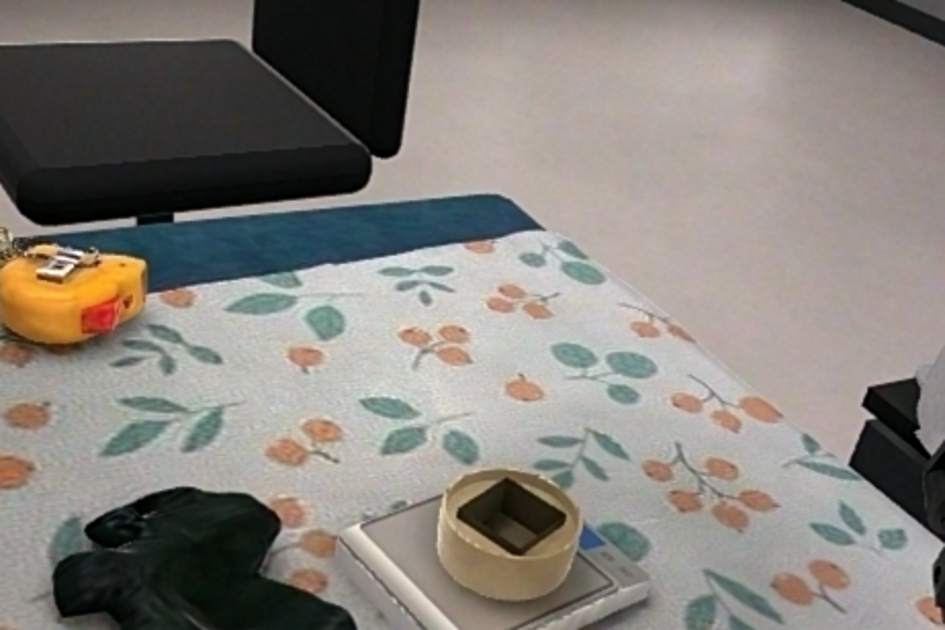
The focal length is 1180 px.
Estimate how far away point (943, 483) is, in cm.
38.8
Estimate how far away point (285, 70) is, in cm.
176.0
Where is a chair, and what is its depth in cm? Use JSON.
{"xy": [324, 74], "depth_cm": 166.5}
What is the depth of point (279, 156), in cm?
150.2
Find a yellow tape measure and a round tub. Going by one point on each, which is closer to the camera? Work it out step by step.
Yellow tape measure: at (29, 289), depth: about 66.4 cm
Round tub: at (534, 530), depth: about 58.5 cm
Depths: 58.5 < 66.4
Answer: round tub
